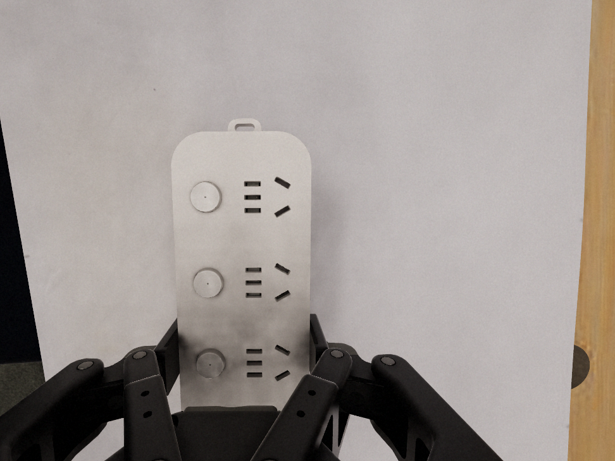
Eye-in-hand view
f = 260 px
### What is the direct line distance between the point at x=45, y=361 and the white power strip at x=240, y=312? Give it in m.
0.251

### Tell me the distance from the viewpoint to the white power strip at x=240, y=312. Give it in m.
0.127

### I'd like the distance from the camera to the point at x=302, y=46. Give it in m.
0.216

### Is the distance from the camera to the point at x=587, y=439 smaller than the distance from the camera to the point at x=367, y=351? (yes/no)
no

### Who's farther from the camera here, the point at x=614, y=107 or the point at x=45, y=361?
point at x=614, y=107

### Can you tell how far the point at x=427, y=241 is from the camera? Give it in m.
0.253

